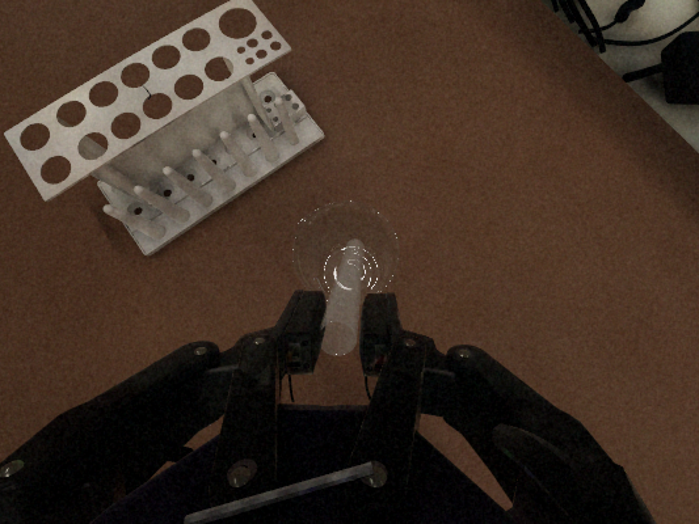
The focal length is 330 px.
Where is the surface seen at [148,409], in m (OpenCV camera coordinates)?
(-0.056, 0.041, 0.094)

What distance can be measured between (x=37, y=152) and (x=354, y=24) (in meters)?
0.34

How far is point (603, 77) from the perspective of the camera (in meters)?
0.35

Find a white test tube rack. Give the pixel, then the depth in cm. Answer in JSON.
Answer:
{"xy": [291, 131], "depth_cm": 33.4}

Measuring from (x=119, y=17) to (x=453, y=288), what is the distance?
50.3 cm

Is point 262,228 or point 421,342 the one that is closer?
point 421,342

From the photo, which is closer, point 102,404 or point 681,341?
point 102,404

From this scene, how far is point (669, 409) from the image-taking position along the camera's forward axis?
11.55 inches

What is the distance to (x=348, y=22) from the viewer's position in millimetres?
390

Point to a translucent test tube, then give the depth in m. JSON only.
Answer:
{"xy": [337, 320], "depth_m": 0.143}

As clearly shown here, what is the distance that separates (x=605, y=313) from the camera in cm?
31.3

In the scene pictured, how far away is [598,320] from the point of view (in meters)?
0.31

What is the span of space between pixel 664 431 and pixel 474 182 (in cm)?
29.8

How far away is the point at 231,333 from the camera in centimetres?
32.8

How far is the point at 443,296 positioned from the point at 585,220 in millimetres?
173

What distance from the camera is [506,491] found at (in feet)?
0.29

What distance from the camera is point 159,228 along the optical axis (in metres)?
0.34

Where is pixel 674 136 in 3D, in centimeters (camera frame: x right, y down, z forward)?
(34.9, -13.4, 33.0)
